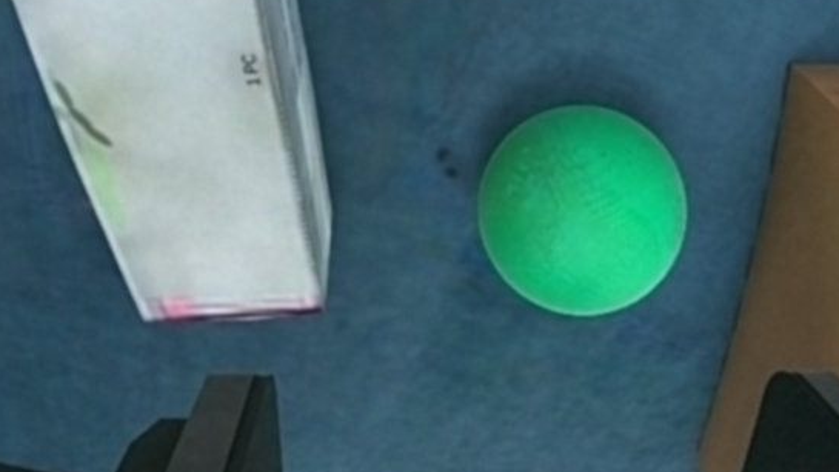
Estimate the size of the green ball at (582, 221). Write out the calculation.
Real span ≈ 5.9 cm
Opposite edges: (582, 106), (582, 315)
Span in pixels = 315 − 106 = 209 px
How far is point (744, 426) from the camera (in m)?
0.292
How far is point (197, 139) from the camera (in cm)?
18.2
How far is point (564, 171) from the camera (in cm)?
18.8
